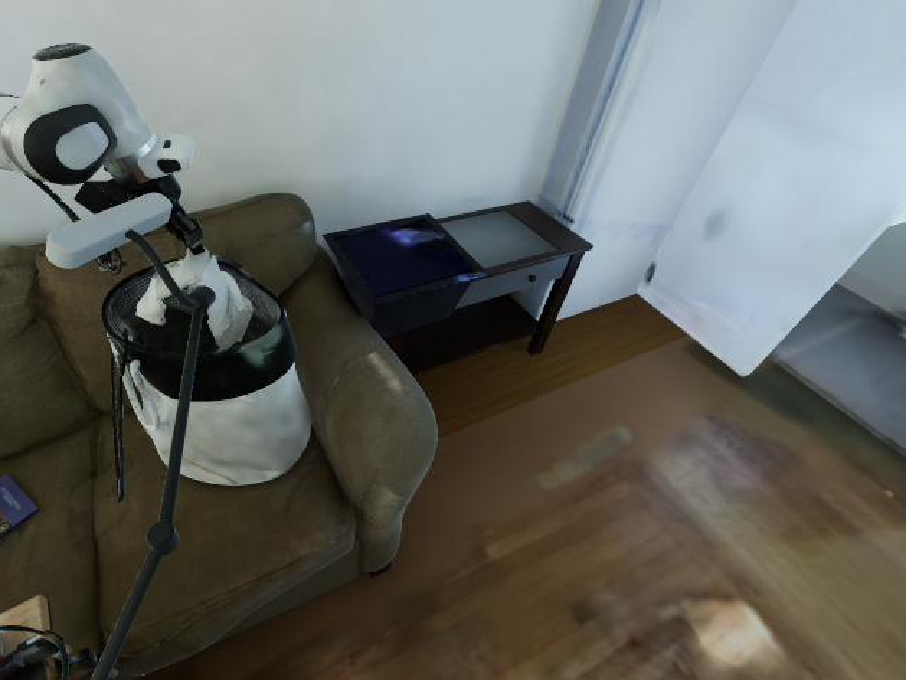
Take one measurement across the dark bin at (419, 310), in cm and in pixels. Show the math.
Real size ≈ 34.6 cm
Edge pixels: (394, 220), (426, 323)
Size in the image = √((426 - 394)² + (323 - 220)²) = 108 px
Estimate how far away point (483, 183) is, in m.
1.886
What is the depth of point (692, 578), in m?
1.484
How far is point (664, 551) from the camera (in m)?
1.544
